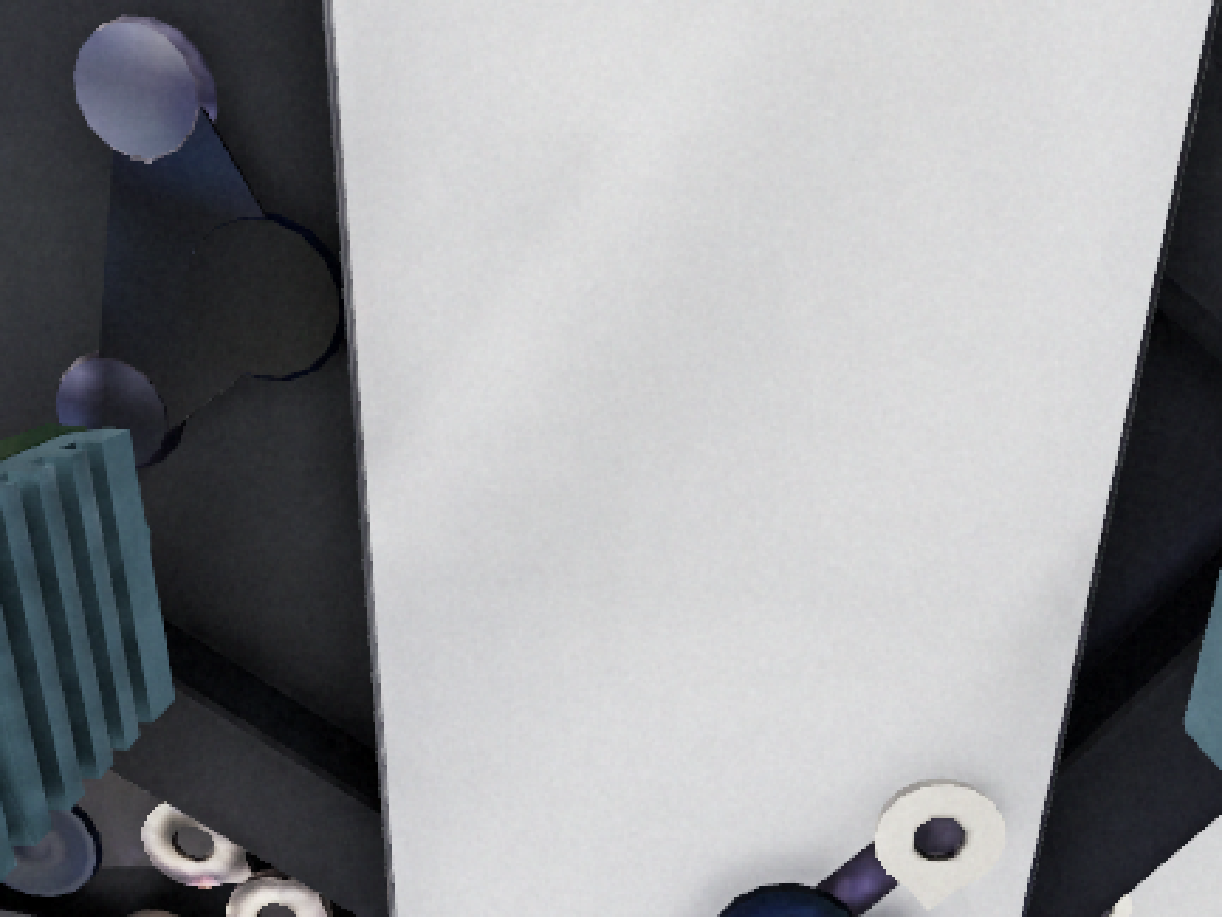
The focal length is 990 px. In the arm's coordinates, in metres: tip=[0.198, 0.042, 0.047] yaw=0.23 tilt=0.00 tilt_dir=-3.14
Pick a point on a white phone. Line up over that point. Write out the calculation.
White phone: at (658, 805)
Going straight down, the gripper lands at: (668, 512)
Gap right in the picture ≈ -0.001 m
Gap up in the picture ≈ -0.034 m
Picture right, in the arm's axes = (cos(yaw), sin(yaw)) = (cos(0.23), sin(0.23)) = (0.974, 0.228)
Picture up, in the arm's axes = (-sin(yaw), cos(yaw)) = (-0.228, 0.974)
Move = gap right · picture right + gap up · picture up = -0.001 · (0.974, 0.228) + (-0.034) · (-0.228, 0.974) = (0.007, -0.033) m
Target = tip + move = (0.198, 0.042) + (0.007, -0.033) = (0.205, 0.009) m
Length of the move = √(0.007² + (-0.033)²) = 0.034 m
Already lined up (within 0.02 m)? 0.034 ≥ 0.02, so no
